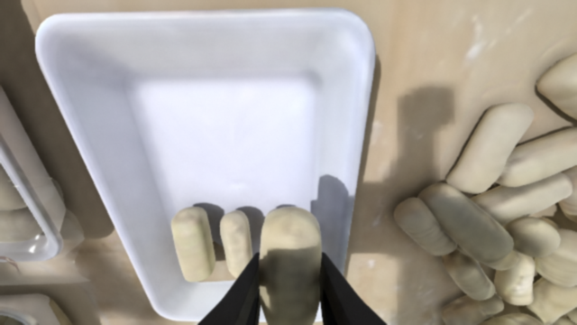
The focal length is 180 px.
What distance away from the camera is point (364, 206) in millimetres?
163

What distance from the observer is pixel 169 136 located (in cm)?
13.6

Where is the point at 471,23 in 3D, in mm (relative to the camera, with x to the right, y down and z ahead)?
(115, -87, 116)

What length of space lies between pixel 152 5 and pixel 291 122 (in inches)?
4.24

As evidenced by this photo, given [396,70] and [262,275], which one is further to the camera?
[396,70]

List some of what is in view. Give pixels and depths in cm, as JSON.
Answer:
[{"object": "dough roll", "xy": [288, 259], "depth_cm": 7.0}]

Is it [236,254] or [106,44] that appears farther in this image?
[236,254]

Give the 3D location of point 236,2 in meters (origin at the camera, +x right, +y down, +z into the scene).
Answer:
(-0.031, -0.096, 0.110)

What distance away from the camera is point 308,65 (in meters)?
0.11

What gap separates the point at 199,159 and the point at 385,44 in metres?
0.15

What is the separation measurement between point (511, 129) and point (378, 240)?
12.6 centimetres

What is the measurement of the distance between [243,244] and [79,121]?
0.13 metres

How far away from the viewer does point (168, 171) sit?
0.15 metres

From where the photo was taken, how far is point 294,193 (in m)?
0.15

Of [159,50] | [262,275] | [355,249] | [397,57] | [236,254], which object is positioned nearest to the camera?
[262,275]

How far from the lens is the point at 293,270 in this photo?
72 mm

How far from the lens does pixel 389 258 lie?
0.19 m

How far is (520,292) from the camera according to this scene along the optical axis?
17.3 centimetres
